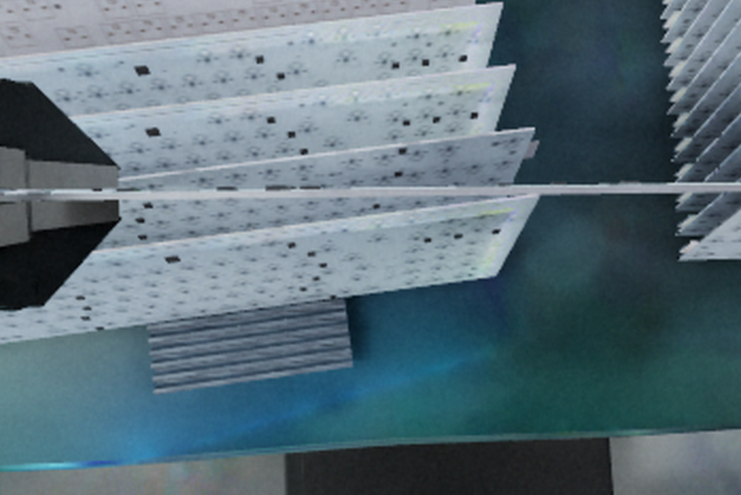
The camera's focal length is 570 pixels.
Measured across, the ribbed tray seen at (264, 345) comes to 2in.
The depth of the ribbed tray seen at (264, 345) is 17in.
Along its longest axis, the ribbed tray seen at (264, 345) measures 6in.
